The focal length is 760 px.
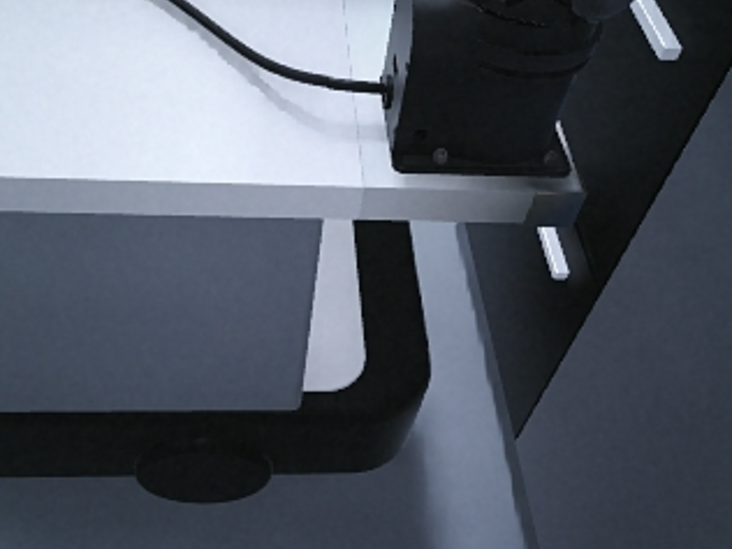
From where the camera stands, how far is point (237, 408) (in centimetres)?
83.6

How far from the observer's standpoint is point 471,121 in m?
0.386

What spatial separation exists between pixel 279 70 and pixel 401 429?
603 millimetres

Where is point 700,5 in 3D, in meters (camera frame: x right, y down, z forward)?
(0.255, -0.205, 0.597)

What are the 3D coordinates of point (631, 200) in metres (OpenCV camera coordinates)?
(0.240, -0.067, 0.705)

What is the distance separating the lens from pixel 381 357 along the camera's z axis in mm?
910

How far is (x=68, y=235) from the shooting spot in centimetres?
59.7

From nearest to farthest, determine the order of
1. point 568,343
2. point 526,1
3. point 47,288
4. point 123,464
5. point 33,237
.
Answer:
point 526,1 → point 33,237 → point 47,288 → point 568,343 → point 123,464

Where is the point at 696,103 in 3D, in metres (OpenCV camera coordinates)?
(0.255, -0.132, 0.603)

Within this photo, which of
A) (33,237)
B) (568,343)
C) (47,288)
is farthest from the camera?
(568,343)

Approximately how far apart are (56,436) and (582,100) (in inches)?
26.62

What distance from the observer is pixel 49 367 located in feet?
2.435

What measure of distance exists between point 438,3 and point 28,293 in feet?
1.517

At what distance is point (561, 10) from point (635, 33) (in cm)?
41.1

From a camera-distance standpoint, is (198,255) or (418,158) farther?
(198,255)

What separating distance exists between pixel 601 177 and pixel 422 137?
0.421 metres

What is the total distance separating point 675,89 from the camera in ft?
2.076

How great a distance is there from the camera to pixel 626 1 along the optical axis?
33.5cm

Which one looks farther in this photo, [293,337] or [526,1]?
[293,337]

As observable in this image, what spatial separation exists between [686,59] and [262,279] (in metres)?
0.387

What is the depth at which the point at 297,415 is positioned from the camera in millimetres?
855

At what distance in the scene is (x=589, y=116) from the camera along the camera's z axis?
0.791 meters

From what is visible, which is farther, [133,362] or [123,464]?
[123,464]
